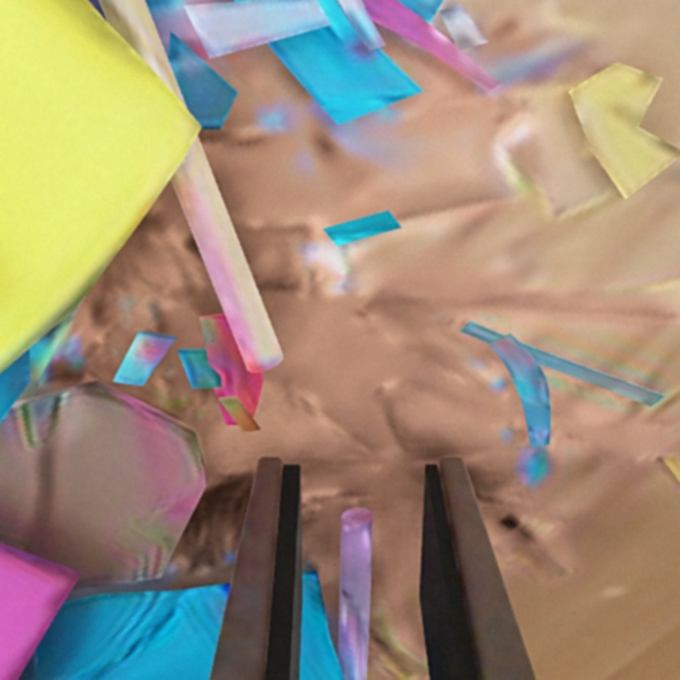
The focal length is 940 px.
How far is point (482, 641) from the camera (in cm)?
12.0
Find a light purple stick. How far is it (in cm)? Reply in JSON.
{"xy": [355, 559], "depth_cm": 17.2}
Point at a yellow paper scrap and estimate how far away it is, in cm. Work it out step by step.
Pixel: (611, 92)
Edges: (600, 71), (660, 172)
Size in the image = sqrt((660 - 600)^2 + (172 - 71)^2) = 117 px
True size: about 1.9 cm
Distance = focal length * true size / size in the image = 940 * 1.9 / 117 = 15.3 cm
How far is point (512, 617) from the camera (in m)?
0.12
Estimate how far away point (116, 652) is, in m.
0.18
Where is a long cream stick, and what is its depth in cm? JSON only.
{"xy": [261, 343], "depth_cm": 13.1}
